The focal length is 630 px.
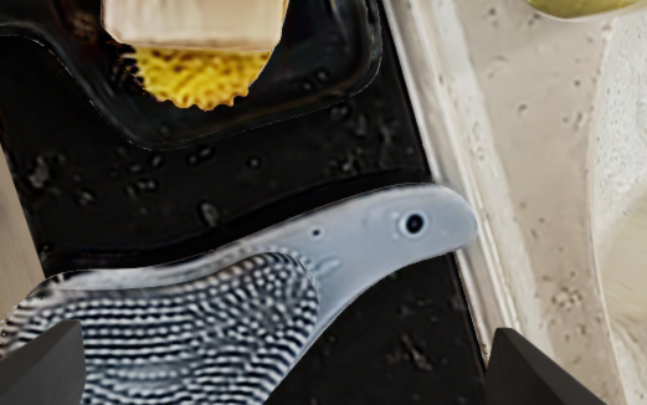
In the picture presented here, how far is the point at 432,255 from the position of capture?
23.7cm

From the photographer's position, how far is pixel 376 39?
0.22 metres

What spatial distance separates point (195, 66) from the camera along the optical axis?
0.621 ft

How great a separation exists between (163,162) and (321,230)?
67 millimetres

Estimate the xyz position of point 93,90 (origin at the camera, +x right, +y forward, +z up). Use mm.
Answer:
(-80, 215, 40)

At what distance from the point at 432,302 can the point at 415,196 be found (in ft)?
0.17

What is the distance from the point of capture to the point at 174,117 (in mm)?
236

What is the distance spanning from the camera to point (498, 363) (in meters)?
0.11

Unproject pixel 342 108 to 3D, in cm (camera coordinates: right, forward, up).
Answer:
(0.7, 24.1, 3.7)

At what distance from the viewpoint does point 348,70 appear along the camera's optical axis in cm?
23.4

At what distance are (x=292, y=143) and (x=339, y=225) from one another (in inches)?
1.52

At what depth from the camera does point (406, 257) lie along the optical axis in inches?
9.27

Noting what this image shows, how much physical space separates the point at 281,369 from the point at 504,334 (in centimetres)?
13.2

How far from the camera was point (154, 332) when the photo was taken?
0.740ft

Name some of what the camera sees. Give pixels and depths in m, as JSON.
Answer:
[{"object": "grey brush", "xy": [260, 295], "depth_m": 0.223}]
